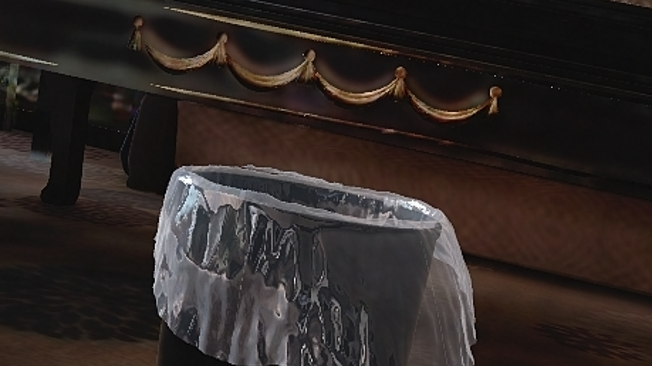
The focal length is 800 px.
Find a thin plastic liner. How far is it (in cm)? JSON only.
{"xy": [229, 248], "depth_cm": 53.7}
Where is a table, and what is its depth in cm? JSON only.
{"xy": [88, 21], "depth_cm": 99.2}
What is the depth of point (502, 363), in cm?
125.7
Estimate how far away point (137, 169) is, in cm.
224.0
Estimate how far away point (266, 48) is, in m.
0.961
